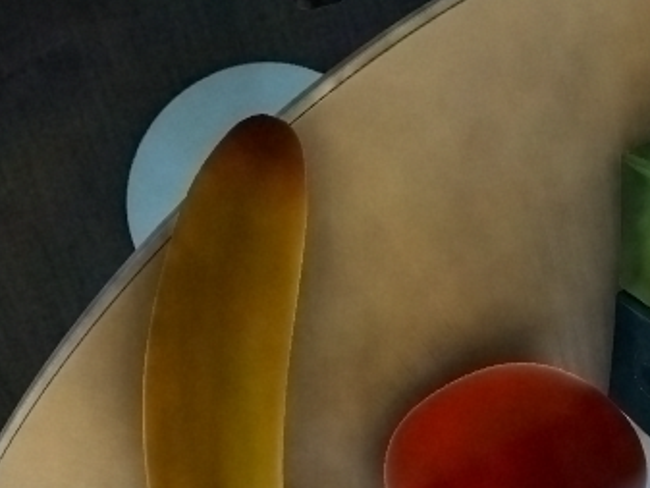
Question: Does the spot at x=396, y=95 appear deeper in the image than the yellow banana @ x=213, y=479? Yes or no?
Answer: yes

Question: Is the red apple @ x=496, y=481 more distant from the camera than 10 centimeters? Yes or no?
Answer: yes

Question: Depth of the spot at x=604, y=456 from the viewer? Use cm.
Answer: approximately 14.8 centimeters

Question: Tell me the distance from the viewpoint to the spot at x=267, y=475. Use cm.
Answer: approximately 14.0 centimeters

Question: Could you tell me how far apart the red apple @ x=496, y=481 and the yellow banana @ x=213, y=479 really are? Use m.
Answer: approximately 0.077 meters

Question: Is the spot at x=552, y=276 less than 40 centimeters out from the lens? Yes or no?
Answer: yes

